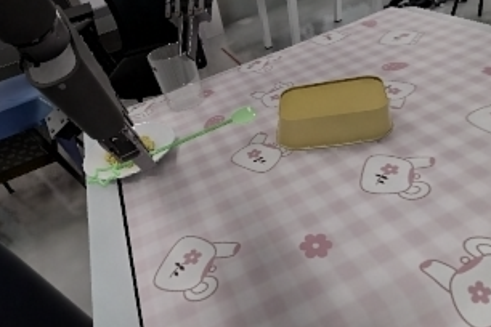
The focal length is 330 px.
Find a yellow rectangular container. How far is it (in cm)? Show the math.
Position in the image: (321, 117)
Opposite edges: (277, 122), (388, 105)
Size in pixels = sqrt((388 - 277)**2 + (122 - 105)**2) = 112 px
Physical size ~ 14.8 cm
Distance from the camera = focal length * physical size / size in pixels = 330 * 14.8 / 112 = 43.6 cm
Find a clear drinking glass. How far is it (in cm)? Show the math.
Position in the image: (166, 66)
Opposite edges: (164, 46), (192, 107)
Size in pixels = sqrt((192 - 164)**2 + (107 - 46)**2) = 67 px
Physical size ~ 12.3 cm
Distance from the camera = focal length * physical size / size in pixels = 330 * 12.3 / 67 = 60.6 cm
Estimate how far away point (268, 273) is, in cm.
34.4
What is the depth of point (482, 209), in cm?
34.9
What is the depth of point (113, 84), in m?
1.756
